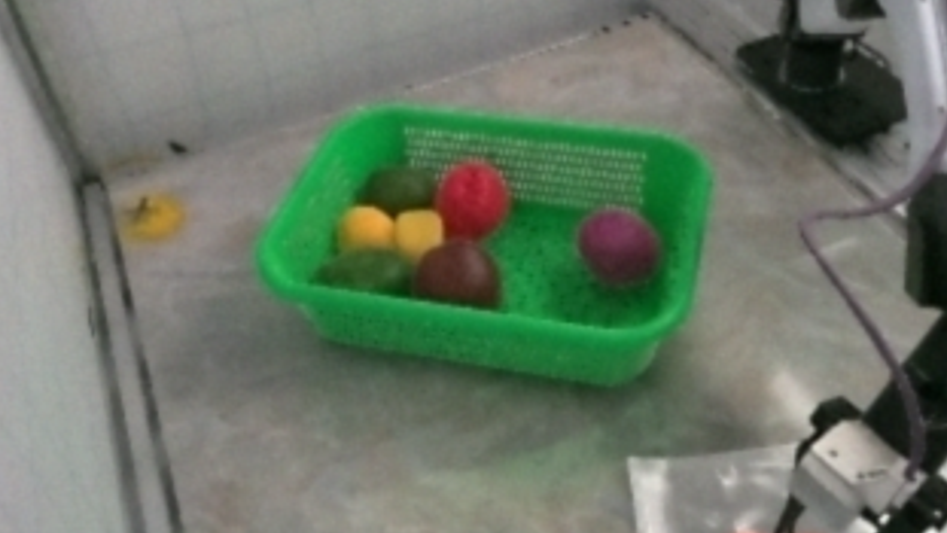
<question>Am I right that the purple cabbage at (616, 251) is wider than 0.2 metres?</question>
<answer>no</answer>
